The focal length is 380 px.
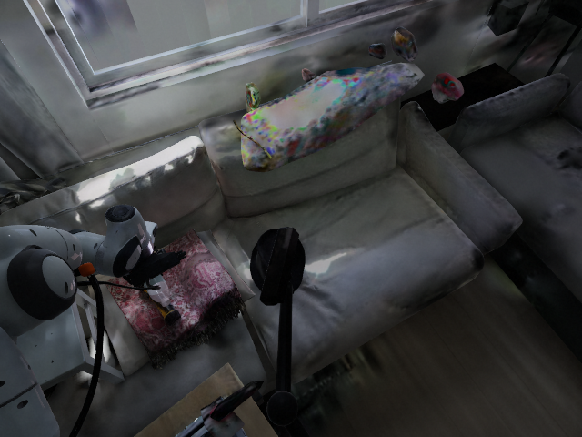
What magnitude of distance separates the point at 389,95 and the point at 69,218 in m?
1.184

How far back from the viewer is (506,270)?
1852 mm

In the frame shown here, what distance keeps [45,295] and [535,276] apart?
6.113ft

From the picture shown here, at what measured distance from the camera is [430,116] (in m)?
1.832

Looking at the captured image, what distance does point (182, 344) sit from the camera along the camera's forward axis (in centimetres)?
126.9

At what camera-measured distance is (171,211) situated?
137.9 cm

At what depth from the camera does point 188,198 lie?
1394 millimetres

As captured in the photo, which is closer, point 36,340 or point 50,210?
point 36,340

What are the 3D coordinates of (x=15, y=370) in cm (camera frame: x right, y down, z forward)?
(-34.5, 19.1, 47.1)

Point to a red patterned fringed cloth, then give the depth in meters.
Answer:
[209, 279], 1.261 meters

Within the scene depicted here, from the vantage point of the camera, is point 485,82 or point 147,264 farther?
point 485,82

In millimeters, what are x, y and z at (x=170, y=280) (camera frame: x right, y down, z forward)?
(-433, 224, 1351)

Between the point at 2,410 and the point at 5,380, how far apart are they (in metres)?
0.033

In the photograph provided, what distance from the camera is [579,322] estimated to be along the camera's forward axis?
1.562 metres

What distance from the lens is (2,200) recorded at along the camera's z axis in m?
1.198

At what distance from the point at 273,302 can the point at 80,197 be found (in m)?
0.866

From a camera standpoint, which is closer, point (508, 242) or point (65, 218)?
point (65, 218)

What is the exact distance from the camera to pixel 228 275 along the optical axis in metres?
1.272
